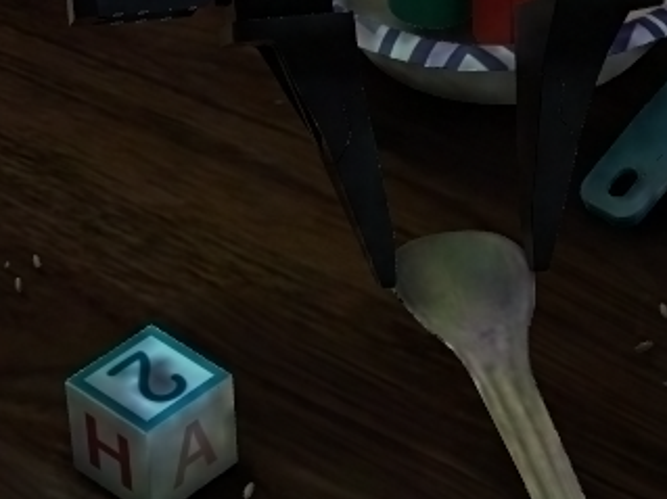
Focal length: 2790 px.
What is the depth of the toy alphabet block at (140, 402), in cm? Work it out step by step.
Actual size ~ 4.1 cm
Edges: (106, 353), (200, 487)
Size in pixels = sqrt((200 - 106)**2 + (487 - 353)**2) = 164 px
Distance = focal length * actual size / size in pixels = 2790 * 4.1 / 164 = 69.7 cm
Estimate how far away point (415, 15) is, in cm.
86.5
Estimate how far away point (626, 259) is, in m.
0.787
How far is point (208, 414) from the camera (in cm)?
69.7
